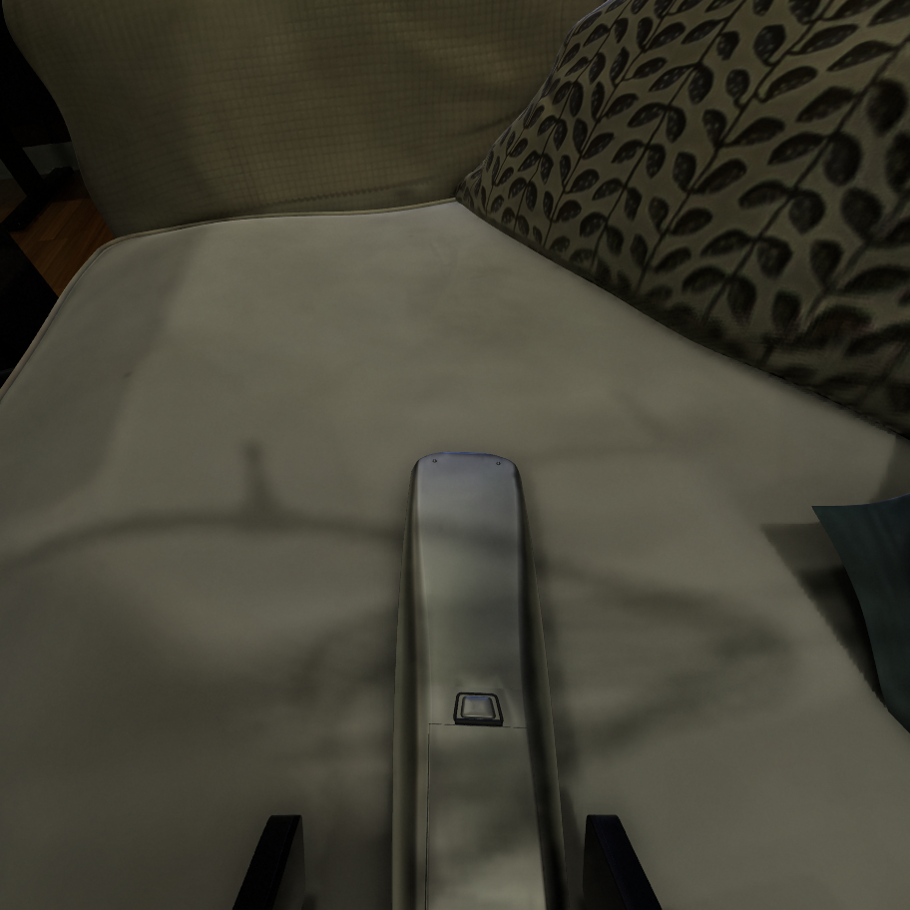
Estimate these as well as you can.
Determine the lateral and vertical displacement of the end effector required to align it with the grey remote at (494, 677) in the end effector's frame. Answer in a sentence.
Answer:
For a straight-on approach to the grey remote at (494, 677), shift the end effector 1.5 centimeters right and 2.6 centimeters up.
Distance of the spot at pixel (109, 403) from the gripper fingertips? Answer in a sentence.
Answer:
The spot at pixel (109, 403) sits 23.3 centimeters from the gripper's fingertips.
tool tip to the spot at pixel (215, 703), distance please
Answer in a sentence.
Answer:
Distance from the claw tips to the spot at pixel (215, 703) is estimated at 7.6 centimeters.
Along the approach direction, how far must the gripper still advance to reach the grey remote at (494, 677)? Answer in a sentence.
Answer:
Ignoring sideways offset, the grey remote at (494, 677) is ahead of the fingertips along the approach axis by 1.8 centimeters.
In which direction and by how much should the end effector translate sideways to align with the spot at pixel (810, 84)? Answer in a sentence.
Answer:
Taken left-right from the claw, the spot at pixel (810, 84) is located 17.4 centimeters right.
The spot at pixel (810, 84): does the gripper go up or down in its camera picture to point straight at it? Answer in a sentence.
Answer:
To aim directly at the spot at pixel (810, 84), the end effector must shift, in its own camera frame, up.
How much further along its pointing direction must the tool tip go to reach the level of the spot at pixel (810, 84)? Answer in a sentence.
Answer:
Looking down the gripper's axis, the fingertips are behind the spot at pixel (810, 84) by 12.7 centimeters.
